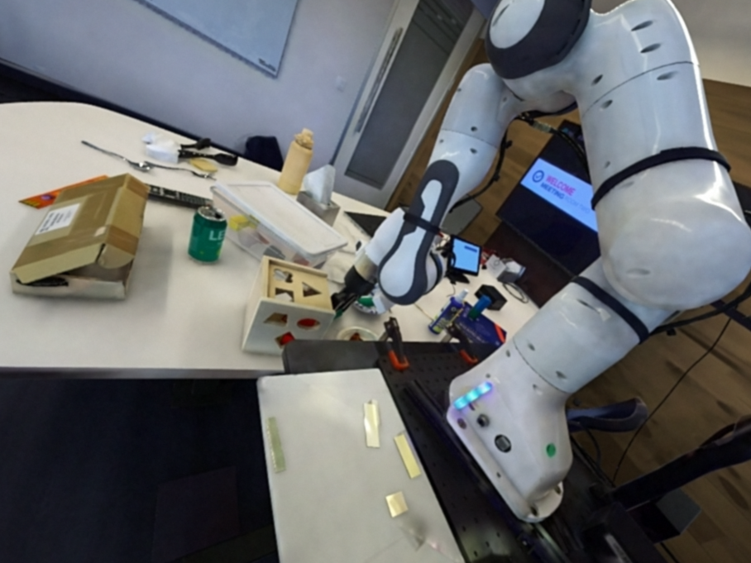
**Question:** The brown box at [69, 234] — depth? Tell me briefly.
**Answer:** It's about 46.2 cm away.

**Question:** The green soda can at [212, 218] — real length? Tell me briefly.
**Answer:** That's around 12.9 cm.

